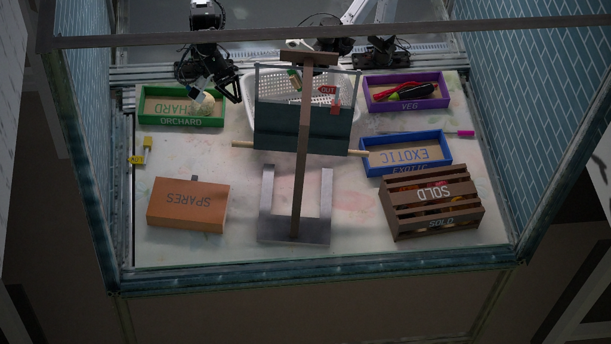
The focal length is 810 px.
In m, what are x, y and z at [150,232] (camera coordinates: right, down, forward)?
(-0.451, 0.174, 2.349)

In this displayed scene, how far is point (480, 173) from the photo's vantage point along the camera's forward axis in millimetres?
2552

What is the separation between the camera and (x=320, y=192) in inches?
97.22

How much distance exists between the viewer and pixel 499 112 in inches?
101.19

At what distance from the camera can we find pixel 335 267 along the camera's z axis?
2332 millimetres

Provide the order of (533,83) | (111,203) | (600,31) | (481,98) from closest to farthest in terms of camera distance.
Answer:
1. (600,31)
2. (533,83)
3. (111,203)
4. (481,98)

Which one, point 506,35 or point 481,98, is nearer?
point 506,35

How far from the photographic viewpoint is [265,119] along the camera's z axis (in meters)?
2.251

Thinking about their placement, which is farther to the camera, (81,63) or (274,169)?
(274,169)

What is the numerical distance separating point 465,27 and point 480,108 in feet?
3.904

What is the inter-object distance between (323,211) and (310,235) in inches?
3.58

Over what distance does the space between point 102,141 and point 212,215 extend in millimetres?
382

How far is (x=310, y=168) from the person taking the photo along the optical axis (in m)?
2.521

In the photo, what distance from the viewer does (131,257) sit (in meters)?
2.312

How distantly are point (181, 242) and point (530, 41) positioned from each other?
1148mm

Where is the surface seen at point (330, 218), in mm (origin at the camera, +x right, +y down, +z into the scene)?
(73, 137, 2397)

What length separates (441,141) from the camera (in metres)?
2.592
